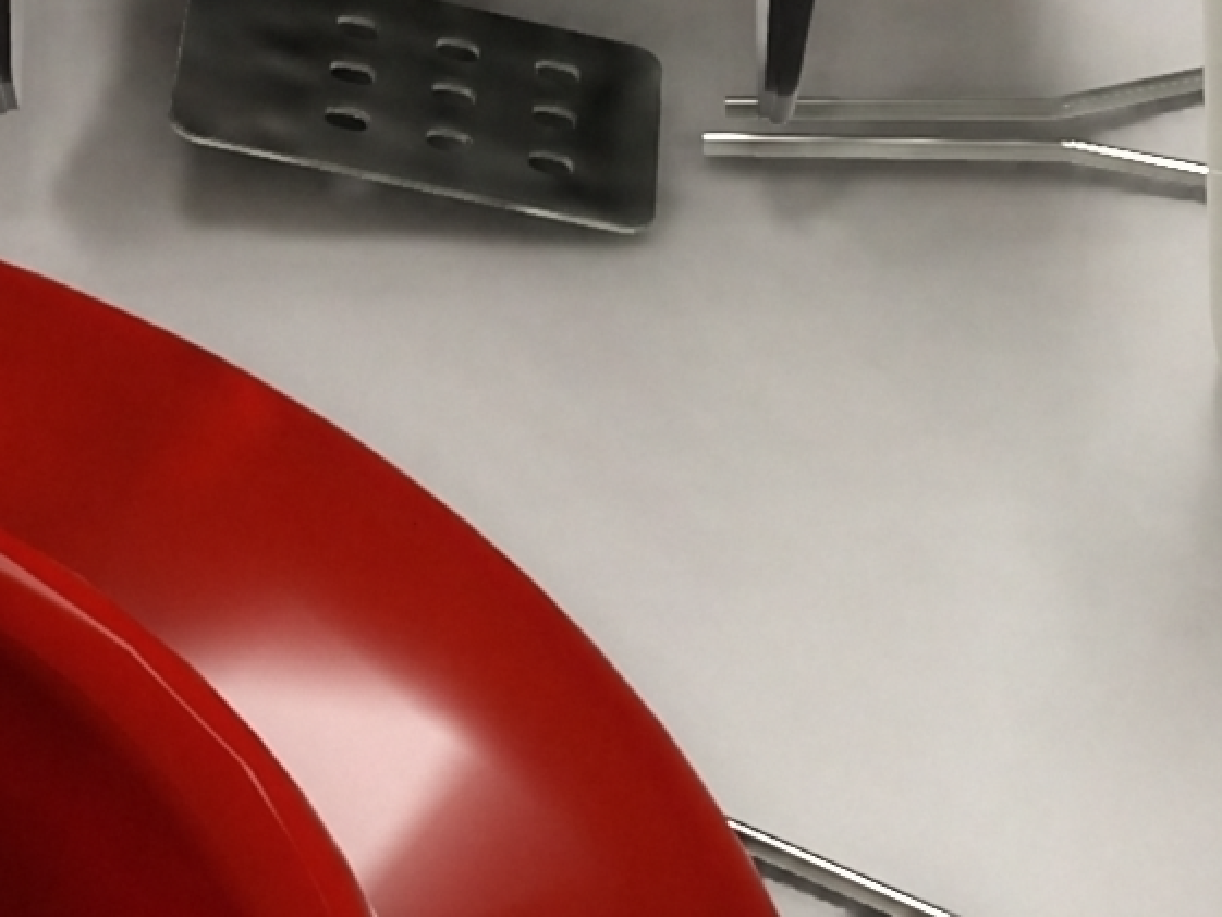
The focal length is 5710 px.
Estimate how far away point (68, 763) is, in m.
0.385
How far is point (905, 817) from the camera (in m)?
0.457
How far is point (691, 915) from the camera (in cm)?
41.2
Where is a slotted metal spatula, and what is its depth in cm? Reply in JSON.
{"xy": [284, 49], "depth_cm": 52.3}
